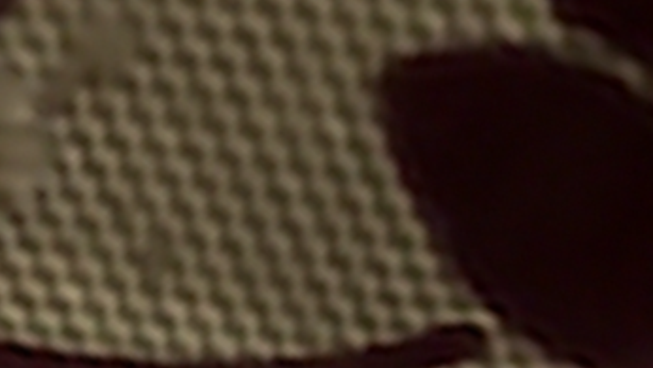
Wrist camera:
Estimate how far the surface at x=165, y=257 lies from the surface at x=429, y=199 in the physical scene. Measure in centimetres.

Estimated: 2.4 cm.

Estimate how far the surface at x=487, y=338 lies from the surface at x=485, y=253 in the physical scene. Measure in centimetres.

Estimated: 0.9 cm.

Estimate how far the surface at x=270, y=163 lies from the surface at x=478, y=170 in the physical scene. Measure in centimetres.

Estimated: 1.8 cm.

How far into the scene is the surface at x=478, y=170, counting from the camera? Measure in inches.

The surface at x=478, y=170 sits about 5.9 in away.

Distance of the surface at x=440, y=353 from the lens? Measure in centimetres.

The surface at x=440, y=353 sits about 15.7 cm away.

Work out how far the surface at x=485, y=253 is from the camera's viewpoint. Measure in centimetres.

Somewhere near 15.3 cm.

